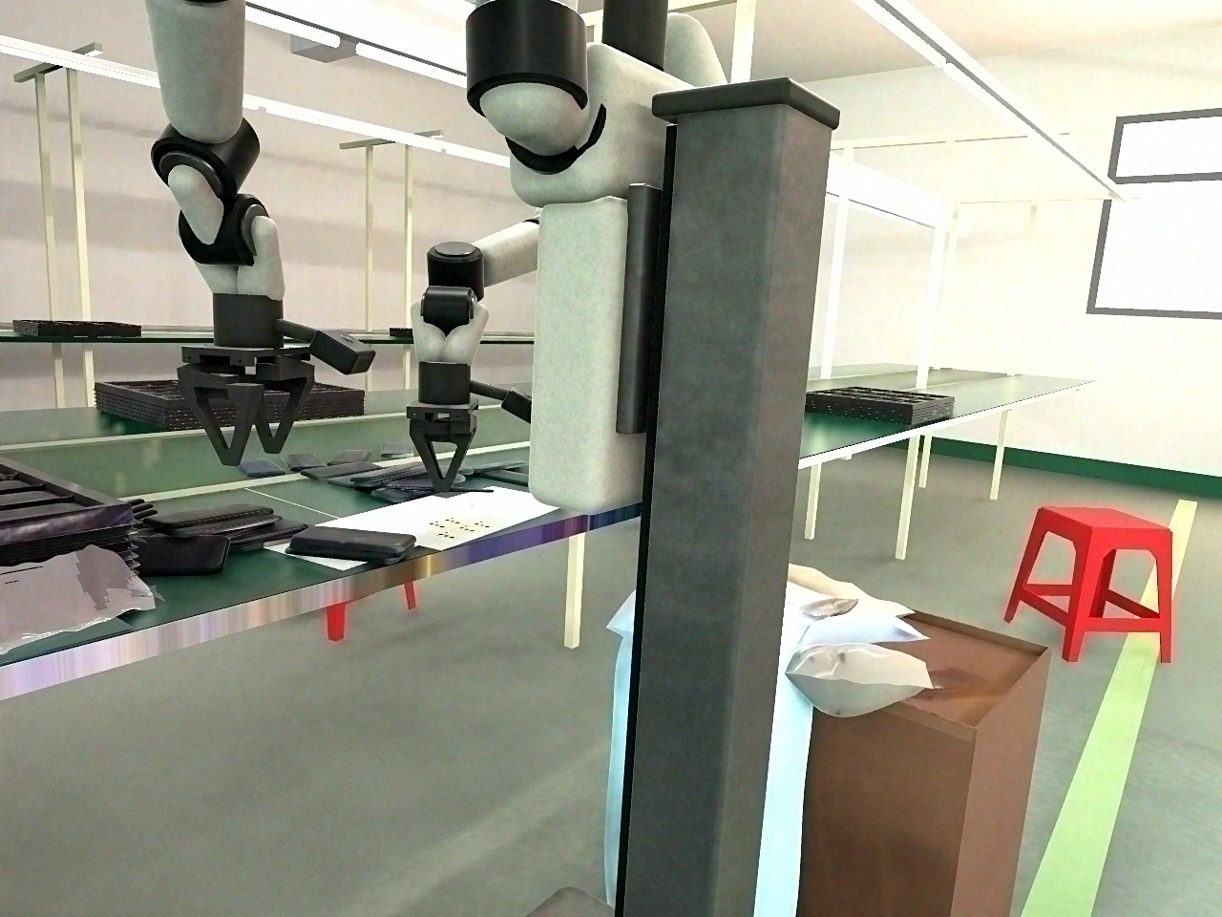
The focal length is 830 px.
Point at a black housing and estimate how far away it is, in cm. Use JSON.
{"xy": [327, 539], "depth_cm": 84.9}
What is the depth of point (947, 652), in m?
1.398
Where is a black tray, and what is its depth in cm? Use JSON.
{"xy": [103, 507], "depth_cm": 65.8}
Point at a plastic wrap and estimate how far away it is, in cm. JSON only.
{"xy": [101, 594], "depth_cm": 65.8}
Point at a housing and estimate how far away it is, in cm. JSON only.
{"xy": [160, 521], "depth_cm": 81.8}
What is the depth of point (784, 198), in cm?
66.4
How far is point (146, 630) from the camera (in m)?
0.655
